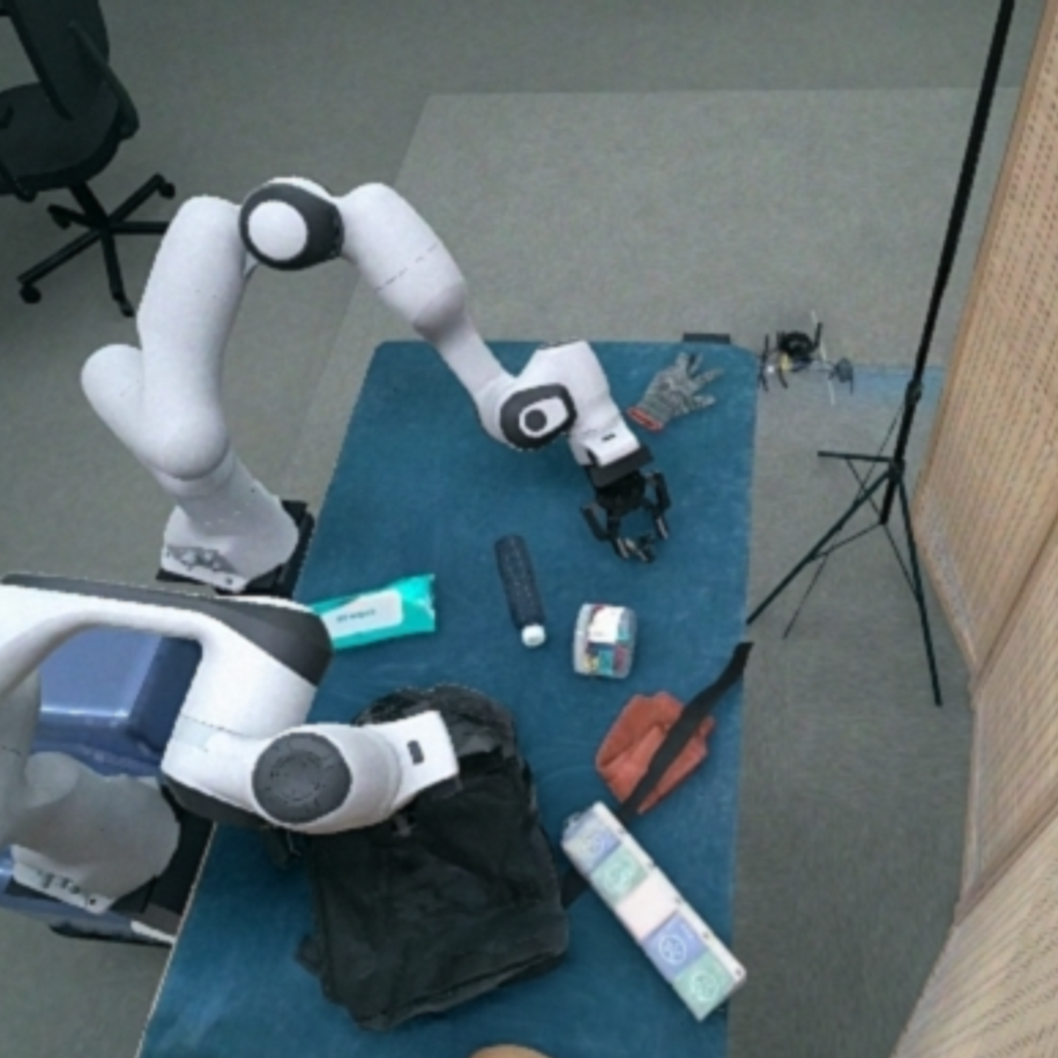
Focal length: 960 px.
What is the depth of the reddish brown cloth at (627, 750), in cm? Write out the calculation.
Physical size ≈ 15.5 cm
Opposite edges: (606, 782), (666, 692)
Size in pixels = √((666 - 606)² + (782 - 692)²) = 108 px
Depth = focal length · physical size / size in pixels = 960 · 15.5 / 108 = 137.8 cm
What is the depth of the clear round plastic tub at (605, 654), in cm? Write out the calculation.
Physical size ≈ 9.6 cm
Opposite edges: (604, 675), (613, 607)
Size in pixels = √((613 - 604)² + (675 - 607)²) = 69 px
Depth = focal length · physical size / size in pixels = 960 · 9.6 / 69 = 133.6 cm
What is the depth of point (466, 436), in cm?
168.7
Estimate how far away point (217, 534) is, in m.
1.472
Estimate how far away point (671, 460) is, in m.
1.621
